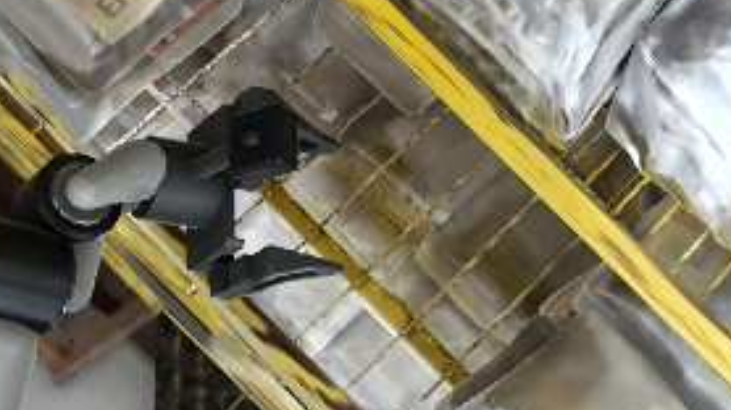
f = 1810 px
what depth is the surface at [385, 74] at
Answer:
about 139.7 cm
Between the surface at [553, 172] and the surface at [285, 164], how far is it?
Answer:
about 17.1 cm
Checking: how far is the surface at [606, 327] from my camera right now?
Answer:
about 125.2 cm
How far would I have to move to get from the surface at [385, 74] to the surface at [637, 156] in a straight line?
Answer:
about 32.6 cm
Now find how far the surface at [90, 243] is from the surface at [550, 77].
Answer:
about 31.9 cm
